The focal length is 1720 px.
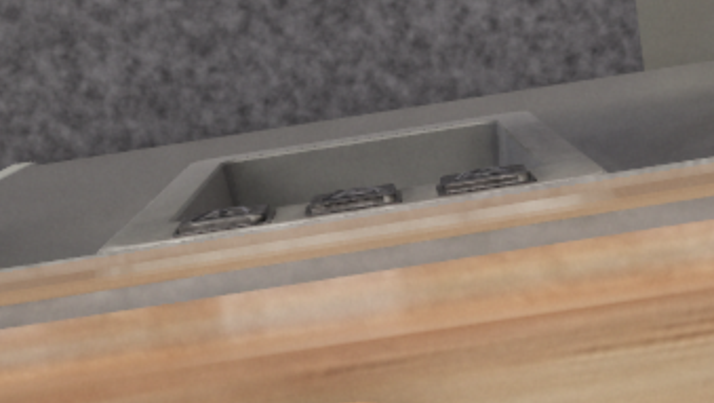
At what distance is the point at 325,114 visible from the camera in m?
0.836

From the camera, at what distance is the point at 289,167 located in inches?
21.01

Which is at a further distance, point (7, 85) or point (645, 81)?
point (7, 85)

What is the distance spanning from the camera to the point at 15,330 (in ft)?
0.784

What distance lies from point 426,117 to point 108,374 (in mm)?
500

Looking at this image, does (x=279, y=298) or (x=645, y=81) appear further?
(x=645, y=81)

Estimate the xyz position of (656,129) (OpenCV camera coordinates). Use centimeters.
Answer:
(9.3, -2.2, 53.8)

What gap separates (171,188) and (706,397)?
0.253 m

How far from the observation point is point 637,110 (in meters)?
0.611

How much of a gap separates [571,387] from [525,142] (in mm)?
210

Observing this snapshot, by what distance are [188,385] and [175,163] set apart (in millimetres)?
461

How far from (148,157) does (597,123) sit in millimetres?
239

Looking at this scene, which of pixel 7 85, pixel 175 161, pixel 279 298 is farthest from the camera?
pixel 7 85

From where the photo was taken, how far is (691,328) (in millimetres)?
238

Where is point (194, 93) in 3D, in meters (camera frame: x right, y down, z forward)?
(-0.078, -0.052, 0.835)

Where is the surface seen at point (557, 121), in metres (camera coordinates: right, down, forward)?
(0.072, -0.029, 0.619)

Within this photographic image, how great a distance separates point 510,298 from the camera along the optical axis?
9.36 inches

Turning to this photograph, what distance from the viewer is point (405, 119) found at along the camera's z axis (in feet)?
2.423

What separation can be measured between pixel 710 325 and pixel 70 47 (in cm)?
63.1

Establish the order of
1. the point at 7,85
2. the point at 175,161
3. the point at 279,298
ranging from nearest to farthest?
the point at 279,298 → the point at 175,161 → the point at 7,85

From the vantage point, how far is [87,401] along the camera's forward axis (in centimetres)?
24.0

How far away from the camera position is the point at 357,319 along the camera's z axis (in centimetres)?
23.8
